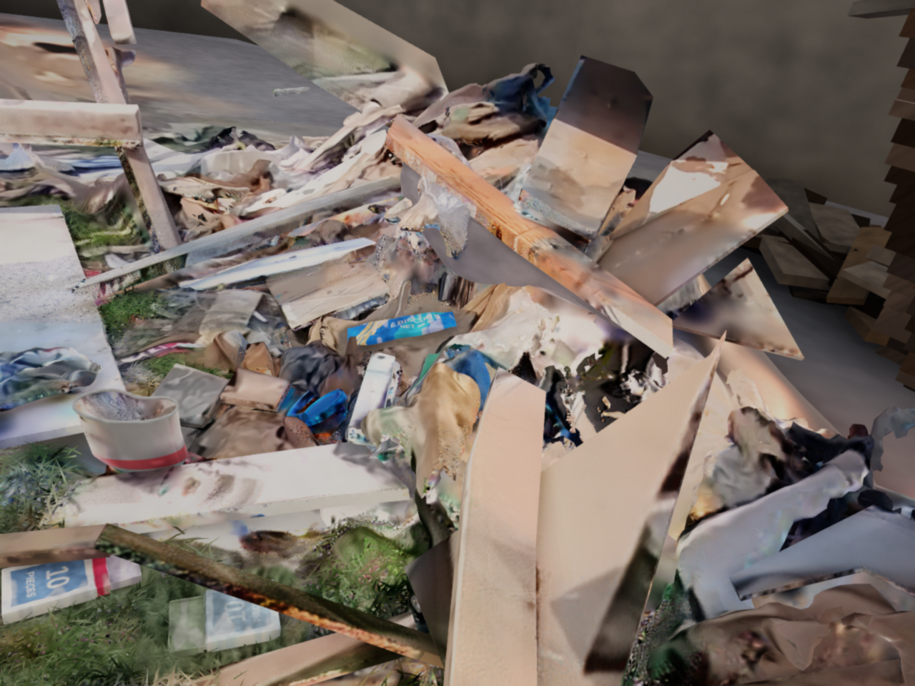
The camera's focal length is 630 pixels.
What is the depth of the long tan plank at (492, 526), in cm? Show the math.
Real size ≈ 7.0 cm
Endpoints: (458, 526), (536, 528)
Apparent size = √((536 − 458)² + (528 − 526)²) = 78 px
Distance from the camera = focal length × real size / apparent size = 630 × 7.0 / 78 = 56.5 cm
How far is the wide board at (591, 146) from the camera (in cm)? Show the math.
Real size ≈ 14.3 cm
Endpoints: (549, 127), (632, 165)
Apparent size = √((632 − 549)² + (165 − 127)²) = 91 px
Distance from the camera = focal length × real size / apparent size = 630 × 14.3 / 91 = 99.0 cm
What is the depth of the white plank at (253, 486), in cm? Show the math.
Real size ≈ 34.6 cm
Endpoints: (55, 511), (389, 469)
Apparent size = √((389 − 55)² + (511 − 469)²) = 337 px
Distance from the camera = focal length × real size / apparent size = 630 × 34.6 / 337 = 64.7 cm
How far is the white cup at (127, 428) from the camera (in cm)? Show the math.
Real size ≈ 9.3 cm
Endpoints: (85, 436), (179, 420)
Apparent size = √((179 − 85)² + (436 − 420)²) = 95 px
Distance from the camera = focal length × real size / apparent size = 630 × 9.3 / 95 = 61.7 cm
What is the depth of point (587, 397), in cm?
80.7
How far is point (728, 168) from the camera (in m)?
0.864
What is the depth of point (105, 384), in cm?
79.5
